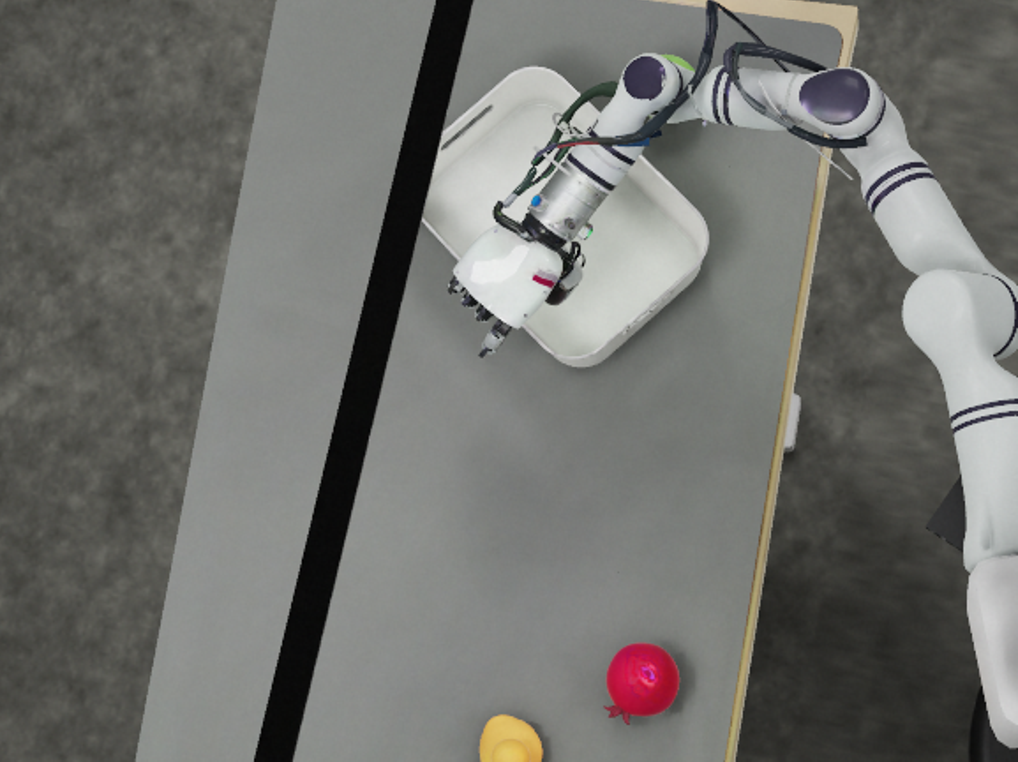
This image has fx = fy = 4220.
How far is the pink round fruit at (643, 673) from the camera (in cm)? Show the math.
Real size ≈ 7.4 cm
Endpoints: (639, 715), (646, 643)
Apparent size = √((646 - 639)² + (715 - 643)²) = 72 px
Distance from the camera = focal length × real size / apparent size = 4220 × 7.4 / 72 = 433.7 cm
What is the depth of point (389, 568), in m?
4.436
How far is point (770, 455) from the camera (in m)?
4.424
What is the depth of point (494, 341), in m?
4.288
